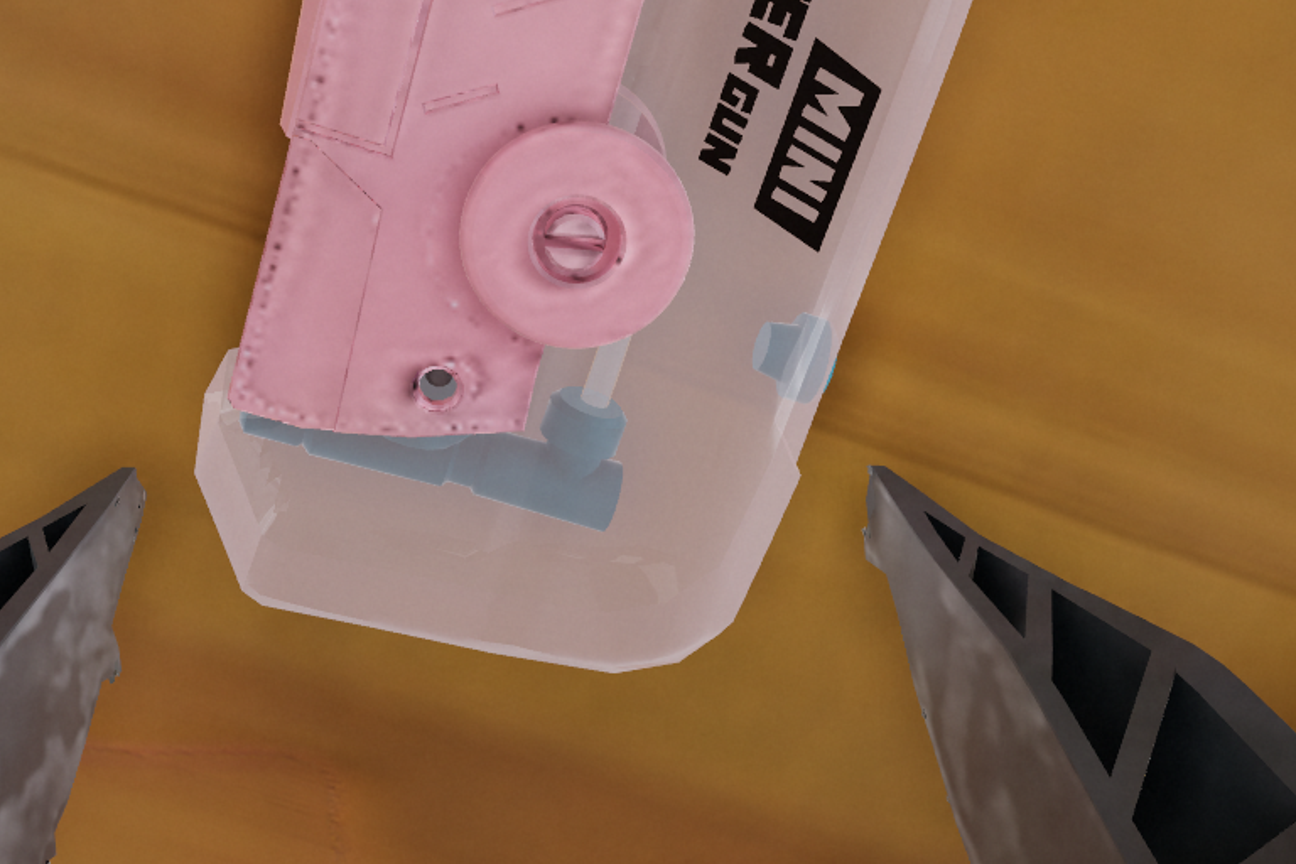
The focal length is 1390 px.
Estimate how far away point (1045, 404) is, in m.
0.160
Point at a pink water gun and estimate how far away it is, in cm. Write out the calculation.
Pixel: (567, 16)
Opposite edges: (283, 102), (885, 231)
Size in pixels = sqrt((885 - 283)**2 + (231 - 102)**2) = 616 px
Real size ~ 5.6 cm
Depth = focal length * real size / size in pixels = 1390 * 5.6 / 616 = 12.6 cm
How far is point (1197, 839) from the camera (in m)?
0.105
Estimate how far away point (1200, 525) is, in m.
0.165
